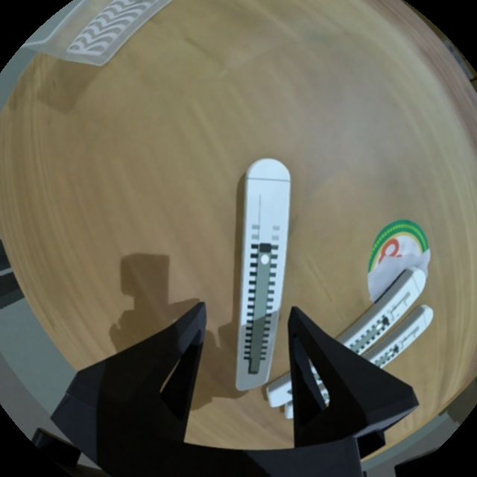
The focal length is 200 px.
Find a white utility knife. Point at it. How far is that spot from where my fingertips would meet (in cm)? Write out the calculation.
Where the fingertips would meet: at (247, 313), depth ≈ 10.4 cm
White utility knife: at (263, 235), depth ≈ 9.8 cm
Ahead = object depth − fingertip depth = 9.8 − 10.4 = -0.6 cm
Right of the fingertips ≈ 0.7 cm
Down from the fingertips ≈ -4.2 cm
Distance = √(ahead² + right² + down²) = √((-0.6)² + 0.7² + (-4.2)²) = 4.3 cm
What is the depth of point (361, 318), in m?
0.111
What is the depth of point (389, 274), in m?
0.108
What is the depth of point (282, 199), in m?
0.094
